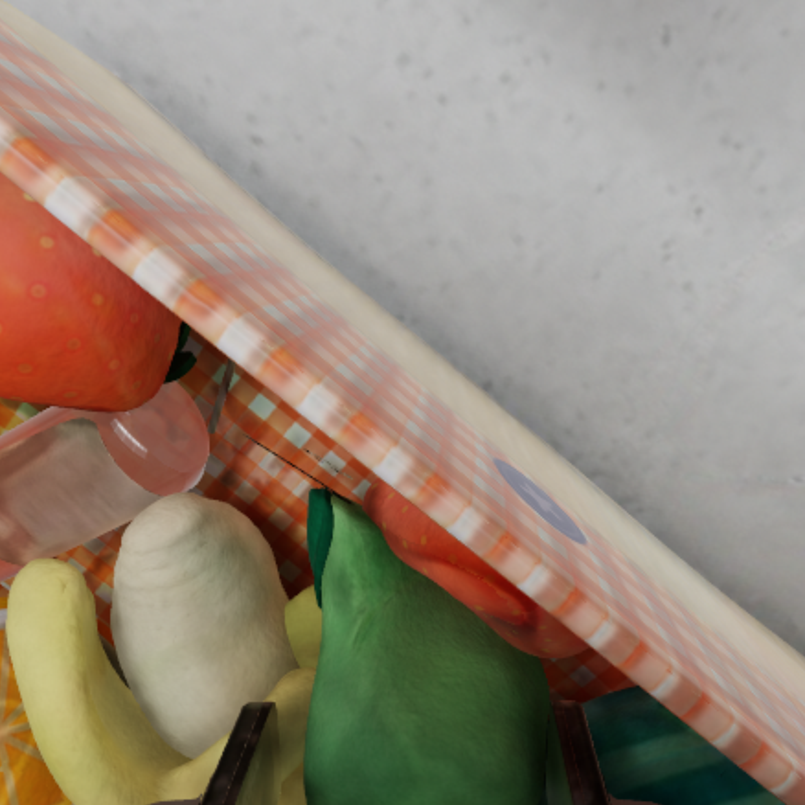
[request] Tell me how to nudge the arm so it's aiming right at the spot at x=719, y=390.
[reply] Right 68 millimeters, then up 65 millimeters.
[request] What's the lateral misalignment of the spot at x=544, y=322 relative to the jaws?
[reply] Right 29 millimeters.
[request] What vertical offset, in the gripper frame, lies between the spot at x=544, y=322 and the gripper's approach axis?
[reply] Up 80 millimeters.
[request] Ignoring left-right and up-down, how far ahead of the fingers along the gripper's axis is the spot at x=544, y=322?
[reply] Approximately 36 millimeters.
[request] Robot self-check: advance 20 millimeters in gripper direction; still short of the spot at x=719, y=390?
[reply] Yes.
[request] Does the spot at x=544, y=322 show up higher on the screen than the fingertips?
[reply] Yes.
